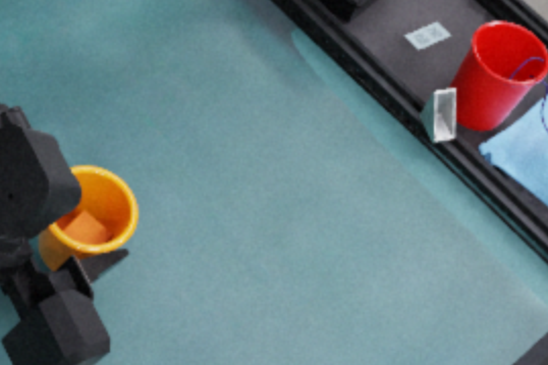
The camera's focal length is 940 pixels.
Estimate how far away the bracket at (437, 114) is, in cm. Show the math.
Real span ≈ 3.9 cm
Edge pixels: (437, 92), (437, 142)
Span in pixels = 142 − 92 = 50 px
Depth = focal length × real span ÷ span in pixels = 940 × 3.9 ÷ 50 = 73.3 cm
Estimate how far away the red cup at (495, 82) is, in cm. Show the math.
Real span ≈ 8.7 cm
Edge pixels: (472, 129), (523, 27)
Span in pixels = √((523 − 472)² + (129 − 27)²) = 114 px
Depth = focal length × real span ÷ span in pixels = 940 × 8.7 ÷ 114 = 71.7 cm
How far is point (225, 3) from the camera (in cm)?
79.5
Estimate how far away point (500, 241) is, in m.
0.715
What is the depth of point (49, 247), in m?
0.588
